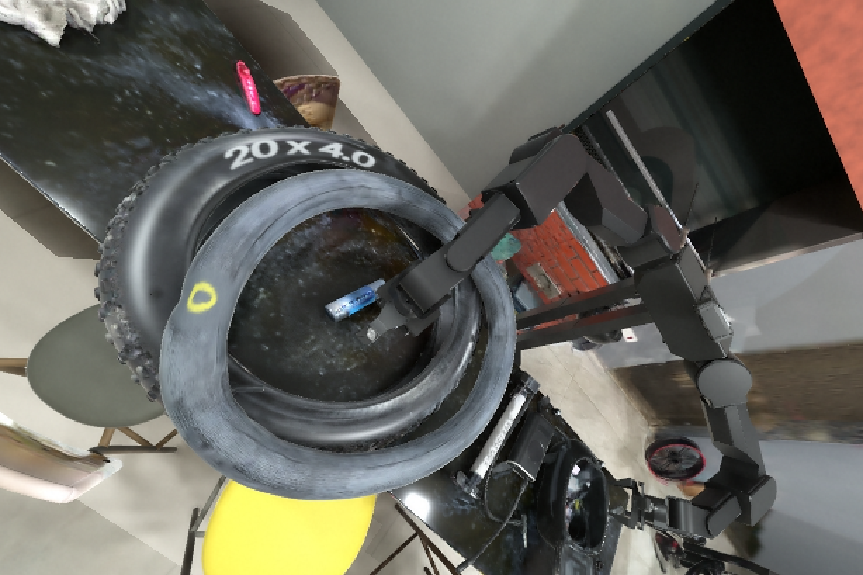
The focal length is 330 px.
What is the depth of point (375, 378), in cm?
63.4
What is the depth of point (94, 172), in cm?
47.2
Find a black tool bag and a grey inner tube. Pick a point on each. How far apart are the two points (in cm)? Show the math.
Black tool bag: pixel (568, 466), depth: about 76.2 cm
Grey inner tube: pixel (184, 340), depth: about 35.6 cm
Offset in the image plane: about 62.3 cm
Depth offset = 76.2 - 35.6 = 40.6 cm
Distance = sqrt(offset in the image plane^2 + depth offset^2) = sqrt(62.3^2 + 40.6^2) = 74.4 cm
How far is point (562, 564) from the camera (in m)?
0.680
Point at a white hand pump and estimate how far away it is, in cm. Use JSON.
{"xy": [478, 470], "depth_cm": 67.0}
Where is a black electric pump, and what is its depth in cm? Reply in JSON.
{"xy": [526, 463], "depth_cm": 74.1}
